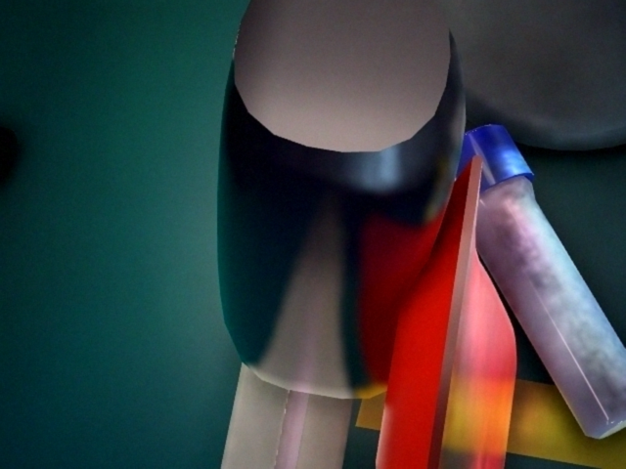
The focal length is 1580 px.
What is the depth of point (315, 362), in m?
0.477
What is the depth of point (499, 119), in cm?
57.3
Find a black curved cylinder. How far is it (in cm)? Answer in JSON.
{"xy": [355, 195], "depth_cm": 36.6}
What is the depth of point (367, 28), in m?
0.371
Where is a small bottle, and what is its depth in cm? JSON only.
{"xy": [597, 374], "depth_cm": 52.1}
